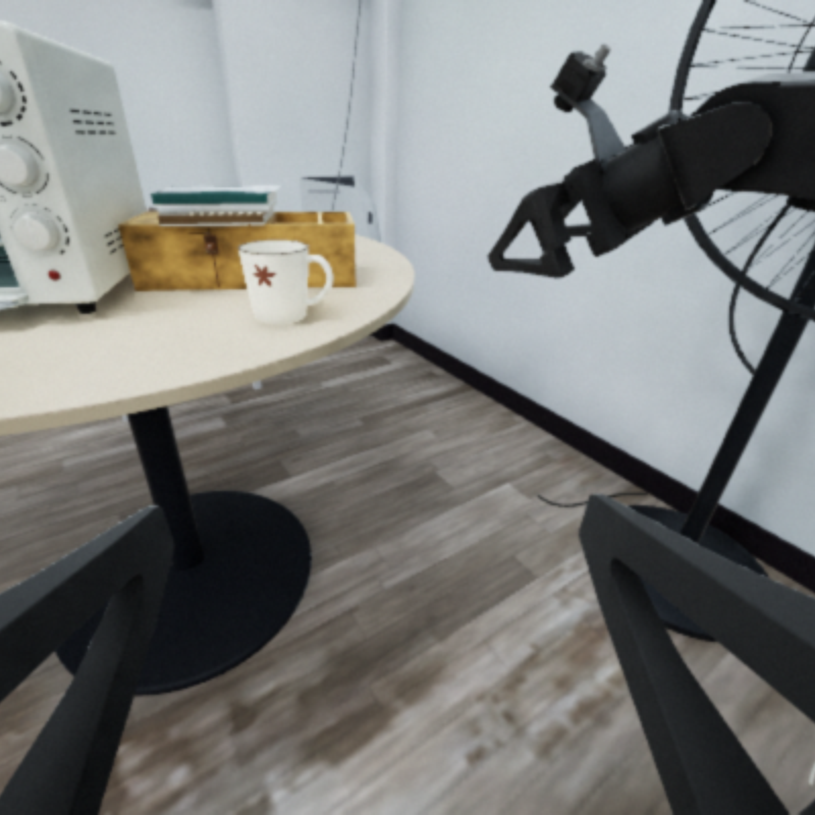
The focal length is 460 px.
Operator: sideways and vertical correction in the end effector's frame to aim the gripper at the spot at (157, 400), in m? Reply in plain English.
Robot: It's 0.189 m left and 0.125 m down in the gripper's frame.
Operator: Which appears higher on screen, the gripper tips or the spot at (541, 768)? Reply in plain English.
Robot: In the shot, the gripper tips appear higher than the spot at (541, 768).
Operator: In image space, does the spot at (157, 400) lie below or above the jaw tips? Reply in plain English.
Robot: In the camera image, the spot at (157, 400) is above the jaw tips.
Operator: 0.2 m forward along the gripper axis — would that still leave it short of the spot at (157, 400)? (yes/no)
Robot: Yes.
